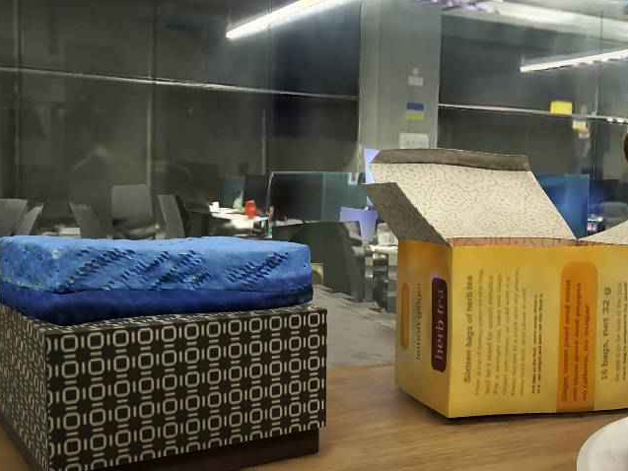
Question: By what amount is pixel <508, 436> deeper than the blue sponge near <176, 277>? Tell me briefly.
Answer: 5.4 cm more distance.

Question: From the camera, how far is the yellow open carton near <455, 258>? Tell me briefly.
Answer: It's about 34.4 cm away.

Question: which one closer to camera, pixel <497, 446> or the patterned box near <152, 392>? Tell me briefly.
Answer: I'd say the patterned box near <152, 392>.

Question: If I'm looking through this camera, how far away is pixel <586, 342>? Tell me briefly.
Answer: About 36.4 cm from the camera.

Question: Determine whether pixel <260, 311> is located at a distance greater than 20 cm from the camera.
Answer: Yes

